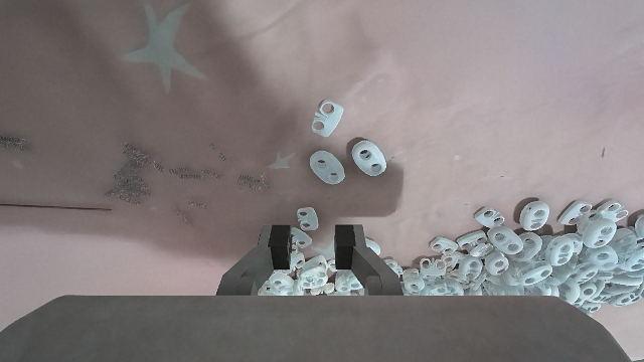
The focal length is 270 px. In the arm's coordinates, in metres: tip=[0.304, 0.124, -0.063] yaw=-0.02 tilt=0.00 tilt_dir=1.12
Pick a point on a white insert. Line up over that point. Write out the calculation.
White insert: at (307, 219)
Where the gripper would land: (314, 205)
Error right in the picture ≈ -0.004 m
Error up in the picture ≈ -0.008 m
Picture right, in the arm's axes = (cos(yaw), sin(yaw)) = (cos(-0.02), sin(-0.02)) = (1.000, -0.020)
Picture up, in the arm's axes = (-sin(yaw), cos(yaw)) = (0.020, 1.000)
Move = error right × picture right + error up × picture up = -0.004 × (1.000, -0.020) + (-0.008) × (0.020, 1.000) = (-0.004, -0.008) m
Target = tip + move = (0.304, 0.124) + (-0.004, -0.008) = (0.300, 0.116) m
Length of the move = √((-0.004)² + (-0.008)²) = 0.009 m
Lined up before the move (within 0.02 m)? 0.009 < 0.02, so yes
